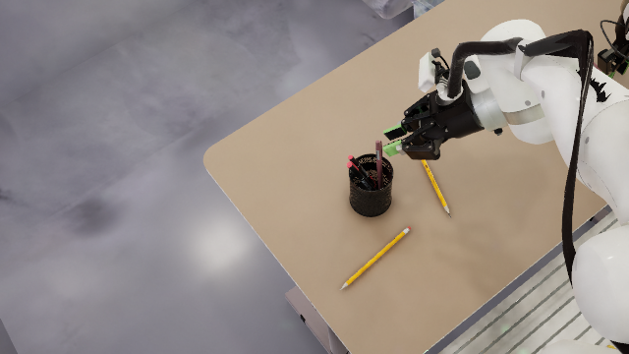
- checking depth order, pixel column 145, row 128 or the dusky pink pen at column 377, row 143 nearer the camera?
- the dusky pink pen at column 377, row 143
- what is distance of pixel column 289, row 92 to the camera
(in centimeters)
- 255cm
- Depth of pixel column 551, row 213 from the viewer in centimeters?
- 122cm
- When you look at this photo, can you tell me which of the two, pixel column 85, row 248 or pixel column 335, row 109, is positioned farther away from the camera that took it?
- pixel column 85, row 248
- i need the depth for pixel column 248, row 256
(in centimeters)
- 219cm
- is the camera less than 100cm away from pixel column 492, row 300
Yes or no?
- no
